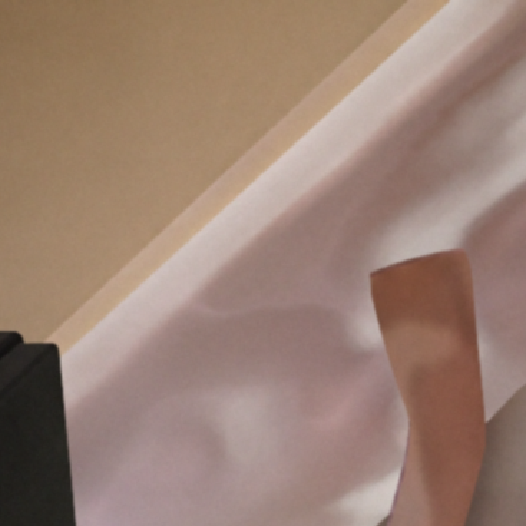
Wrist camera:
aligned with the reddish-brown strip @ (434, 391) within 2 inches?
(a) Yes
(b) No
a

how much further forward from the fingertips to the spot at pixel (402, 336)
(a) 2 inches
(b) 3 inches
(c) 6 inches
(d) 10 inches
b

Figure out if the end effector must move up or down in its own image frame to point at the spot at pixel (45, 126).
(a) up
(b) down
a

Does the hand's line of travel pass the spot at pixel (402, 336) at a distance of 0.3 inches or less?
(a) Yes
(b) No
b

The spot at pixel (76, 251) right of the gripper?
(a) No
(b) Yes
a

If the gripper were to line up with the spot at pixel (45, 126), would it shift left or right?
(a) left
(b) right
a

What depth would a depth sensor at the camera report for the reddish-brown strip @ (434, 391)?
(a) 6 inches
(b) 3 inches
a

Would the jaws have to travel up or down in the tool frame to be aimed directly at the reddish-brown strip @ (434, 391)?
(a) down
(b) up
a

